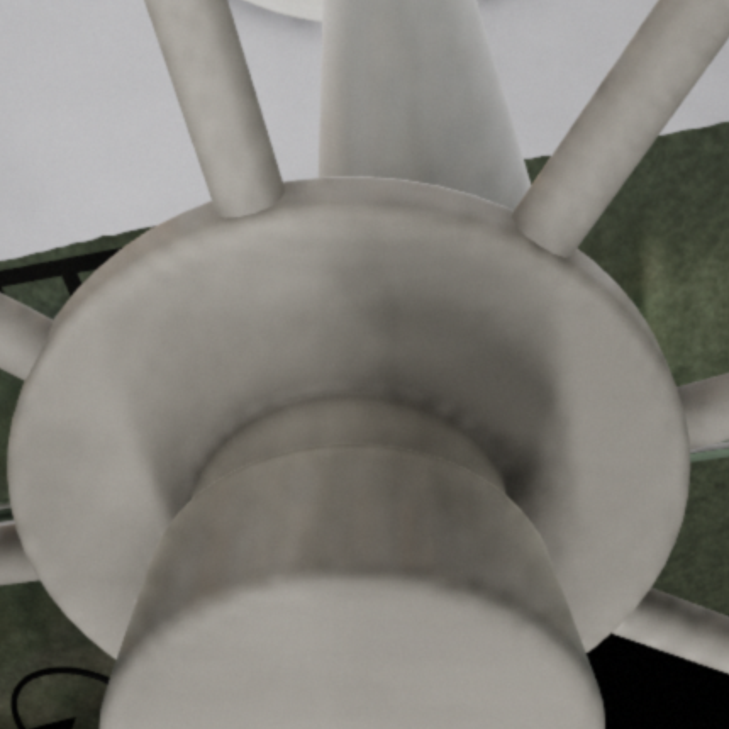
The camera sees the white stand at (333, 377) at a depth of 2.7 inches.
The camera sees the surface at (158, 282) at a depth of 2.5 inches.
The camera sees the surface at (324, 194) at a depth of 2.5 inches.
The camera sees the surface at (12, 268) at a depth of 49.8 inches.
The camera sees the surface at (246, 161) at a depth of 2.4 inches.
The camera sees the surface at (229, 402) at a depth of 2.7 inches.
